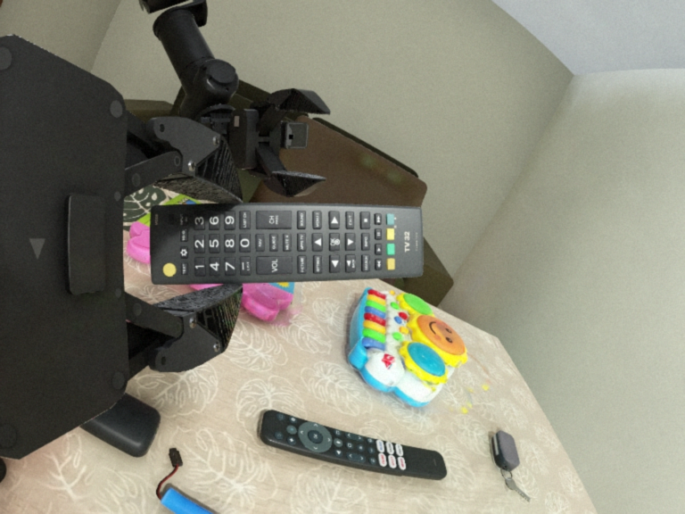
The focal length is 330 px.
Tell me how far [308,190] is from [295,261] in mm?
190

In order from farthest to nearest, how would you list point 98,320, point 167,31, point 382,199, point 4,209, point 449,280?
1. point 449,280
2. point 382,199
3. point 167,31
4. point 98,320
5. point 4,209

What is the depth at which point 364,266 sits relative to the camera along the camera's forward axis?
0.671 feet

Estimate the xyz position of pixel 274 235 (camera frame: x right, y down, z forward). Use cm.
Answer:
(-4.0, -1.3, 18.9)

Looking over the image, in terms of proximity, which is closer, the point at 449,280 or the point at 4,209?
the point at 4,209

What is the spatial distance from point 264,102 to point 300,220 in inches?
10.29

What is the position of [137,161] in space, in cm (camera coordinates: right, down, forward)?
(-7.3, -3.4, 10.0)

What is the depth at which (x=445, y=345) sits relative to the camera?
0.455 meters

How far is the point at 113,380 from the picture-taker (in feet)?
0.208

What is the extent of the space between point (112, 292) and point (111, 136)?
0.038 meters

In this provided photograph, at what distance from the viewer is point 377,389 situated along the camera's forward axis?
400mm

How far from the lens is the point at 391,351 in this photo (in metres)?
0.415

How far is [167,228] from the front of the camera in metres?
0.174

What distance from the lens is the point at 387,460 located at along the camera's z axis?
28.3 cm

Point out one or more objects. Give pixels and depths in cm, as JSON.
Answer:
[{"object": "blue battery pack", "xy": [185, 506], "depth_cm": 15.8}, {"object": "slim black remote", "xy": [342, 445], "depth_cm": 27.7}, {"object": "dark car key", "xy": [509, 458], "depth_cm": 35.5}, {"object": "colourful toy piano", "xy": [413, 338], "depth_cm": 46.3}]

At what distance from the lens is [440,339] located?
462mm

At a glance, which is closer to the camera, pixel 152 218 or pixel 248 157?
pixel 152 218

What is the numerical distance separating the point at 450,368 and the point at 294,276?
36.0 centimetres
